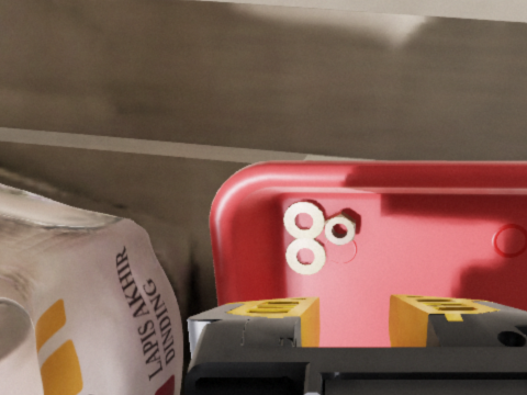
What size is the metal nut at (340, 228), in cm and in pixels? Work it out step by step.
Physical size ≈ 1.6 cm
Edge pixels: (340, 211), (340, 245)
Size in the image = 245 − 211 = 34 px
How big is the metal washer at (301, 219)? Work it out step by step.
Physical size ≈ 1.9 cm
Edge pixels: (283, 219), (324, 219)
Size in the image = 324 − 283 = 41 px
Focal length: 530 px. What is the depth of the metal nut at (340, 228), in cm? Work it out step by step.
Distance from the camera = focal length × physical size / size in the image = 530 × 1.6 / 34 = 24.9 cm
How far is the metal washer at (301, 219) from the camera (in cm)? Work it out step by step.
Distance from the camera = focal length × physical size / size in the image = 530 × 1.9 / 41 = 24.6 cm
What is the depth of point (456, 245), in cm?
24.2
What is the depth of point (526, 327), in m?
0.118
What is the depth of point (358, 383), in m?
0.093
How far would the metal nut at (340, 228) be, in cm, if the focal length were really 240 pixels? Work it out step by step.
Distance from the camera = focal length × physical size / size in the image = 240 × 1.6 / 34 = 11.3 cm
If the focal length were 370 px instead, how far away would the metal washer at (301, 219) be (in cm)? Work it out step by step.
Distance from the camera = focal length × physical size / size in the image = 370 × 1.9 / 41 = 17.1 cm
